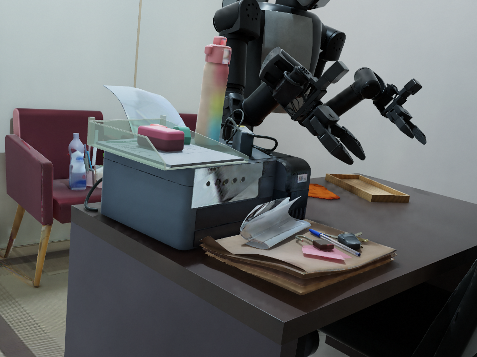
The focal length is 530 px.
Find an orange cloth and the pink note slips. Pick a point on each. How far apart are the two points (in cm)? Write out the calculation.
Orange cloth: at (316, 190), depth ≈ 174.8 cm
Pink note slips: at (314, 252), depth ≈ 103.5 cm
Gap in the image plane ≈ 15.3 cm
Depth gap = 174.8 − 103.5 = 71.3 cm
Distance = √(gap in the image plane² + depth gap²) = √(15.3² + 71.3²) = 72.9 cm
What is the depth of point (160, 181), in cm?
109.1
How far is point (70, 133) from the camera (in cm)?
291.4
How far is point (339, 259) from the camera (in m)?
1.00
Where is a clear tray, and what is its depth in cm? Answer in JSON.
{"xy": [119, 139], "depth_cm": 106.0}
